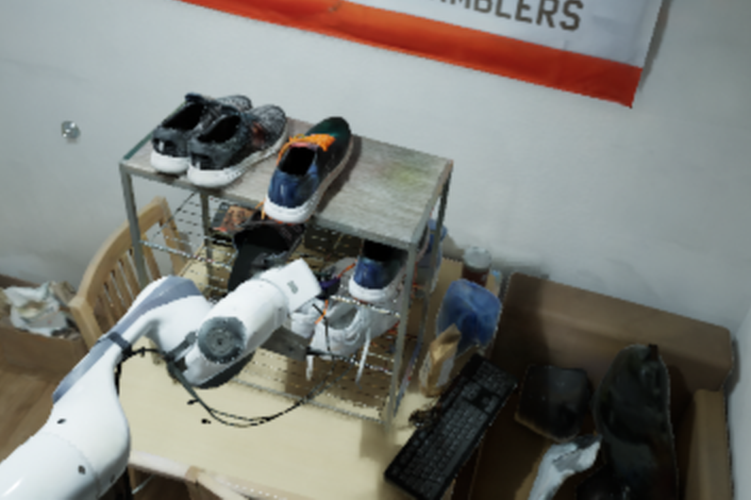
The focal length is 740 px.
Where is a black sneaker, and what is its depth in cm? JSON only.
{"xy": [175, 137], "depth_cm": 143.1}
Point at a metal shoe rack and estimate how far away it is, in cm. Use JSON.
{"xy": [381, 205], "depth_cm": 150.8}
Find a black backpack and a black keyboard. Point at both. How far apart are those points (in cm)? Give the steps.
Black backpack: at (637, 462), depth ≈ 200.1 cm
Black keyboard: at (477, 379), depth ≈ 195.7 cm
Difference in the image plane ≈ 48.9 cm
Depth difference = 200.1 - 195.7 = 4.4 cm
Distance = √(difference in the image plane² + depth difference²) = √(48.9² + 4.4²) = 49.1 cm
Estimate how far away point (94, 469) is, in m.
0.89
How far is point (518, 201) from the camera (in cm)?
215.7
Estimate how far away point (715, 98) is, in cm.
184.2
